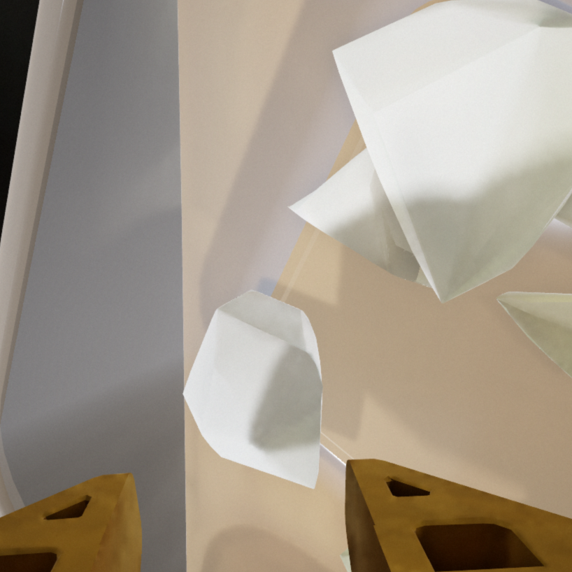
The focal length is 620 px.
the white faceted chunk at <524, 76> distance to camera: 78 millimeters
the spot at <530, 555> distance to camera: 65 millimeters
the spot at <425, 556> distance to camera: 64 millimeters
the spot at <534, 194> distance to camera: 85 millimeters
